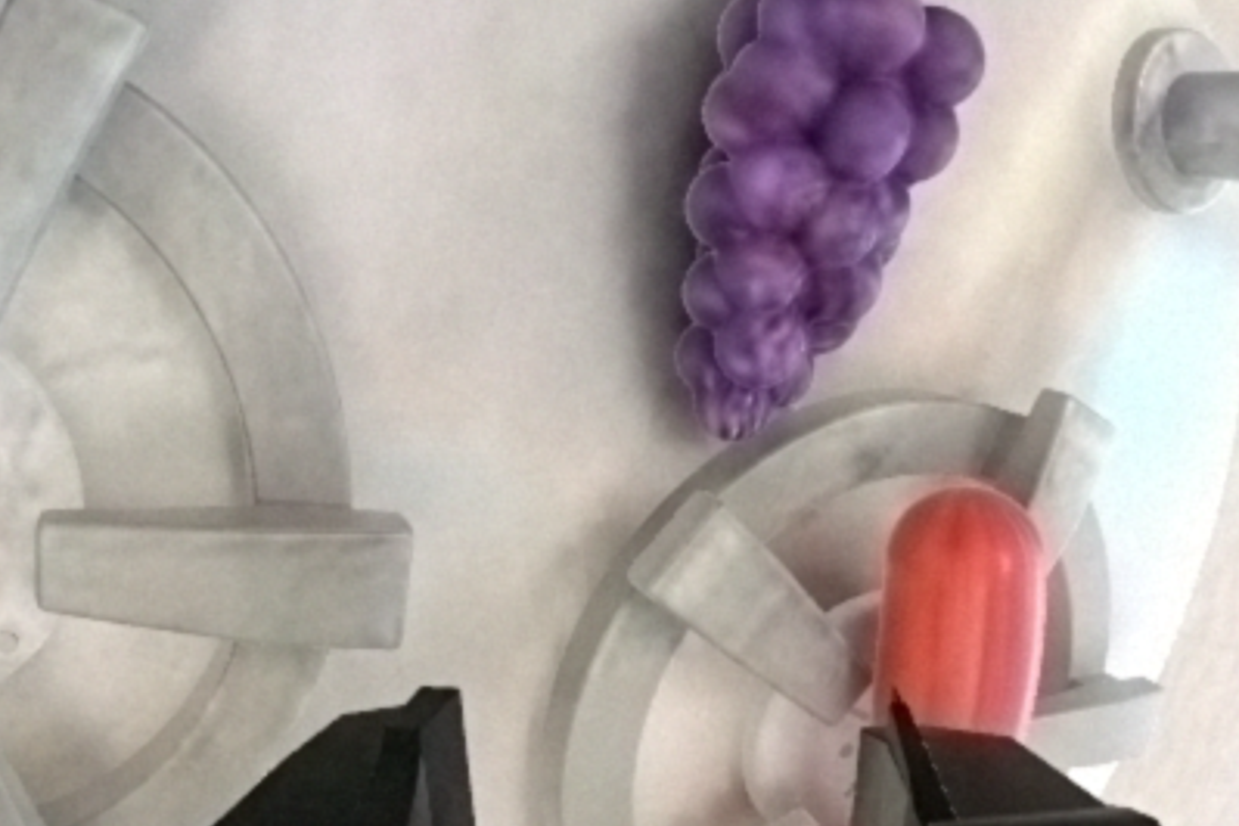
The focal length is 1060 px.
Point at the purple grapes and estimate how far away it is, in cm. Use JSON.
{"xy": [815, 97], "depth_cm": 13.3}
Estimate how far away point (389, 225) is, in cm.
14.3
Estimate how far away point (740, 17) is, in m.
0.139
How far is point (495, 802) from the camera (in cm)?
16.9
